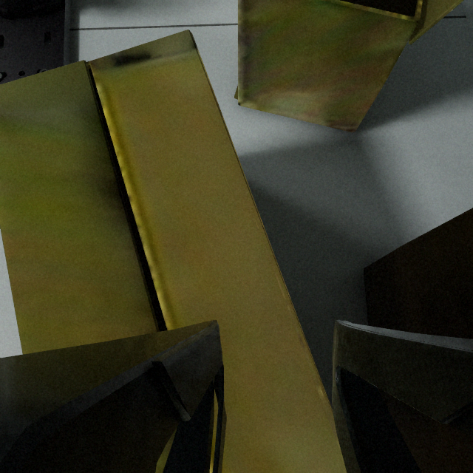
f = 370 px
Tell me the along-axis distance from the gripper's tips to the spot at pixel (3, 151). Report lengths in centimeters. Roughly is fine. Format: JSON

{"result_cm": 8}

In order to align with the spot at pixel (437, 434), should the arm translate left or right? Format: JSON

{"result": "right"}

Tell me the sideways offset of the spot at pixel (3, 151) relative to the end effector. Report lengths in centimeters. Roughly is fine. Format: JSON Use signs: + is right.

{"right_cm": -11}

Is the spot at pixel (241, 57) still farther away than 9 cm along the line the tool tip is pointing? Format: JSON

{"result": true}

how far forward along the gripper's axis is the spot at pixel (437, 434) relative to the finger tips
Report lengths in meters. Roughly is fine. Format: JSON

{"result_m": 0.07}

